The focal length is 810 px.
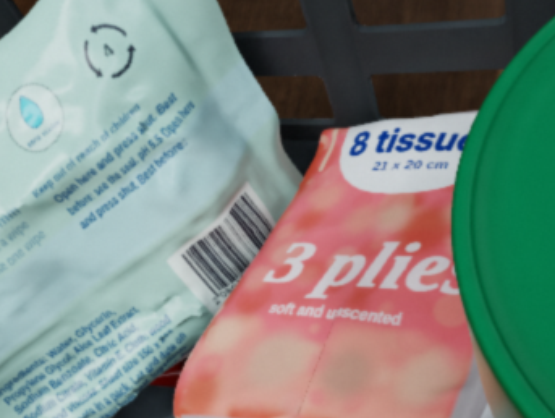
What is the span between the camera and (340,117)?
168mm

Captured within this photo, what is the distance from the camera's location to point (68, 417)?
5.98 inches

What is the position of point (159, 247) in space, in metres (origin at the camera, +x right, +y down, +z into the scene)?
(-0.021, 0.007, 0.145)

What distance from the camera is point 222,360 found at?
0.14 meters

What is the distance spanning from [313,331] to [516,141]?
6.0cm

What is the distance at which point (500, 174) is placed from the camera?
79mm

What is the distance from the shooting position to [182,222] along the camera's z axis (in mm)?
144

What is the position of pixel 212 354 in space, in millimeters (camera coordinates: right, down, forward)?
(-11, 25, 138)

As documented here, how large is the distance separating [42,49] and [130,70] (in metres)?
0.01

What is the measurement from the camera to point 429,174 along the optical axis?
0.477 feet

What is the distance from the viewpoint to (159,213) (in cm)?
14.3

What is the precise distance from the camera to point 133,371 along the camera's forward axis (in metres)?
0.15

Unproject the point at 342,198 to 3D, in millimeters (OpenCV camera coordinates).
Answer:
(12, -2, 152)

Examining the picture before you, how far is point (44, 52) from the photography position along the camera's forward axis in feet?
0.45

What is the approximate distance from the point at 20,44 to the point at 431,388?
8.8cm
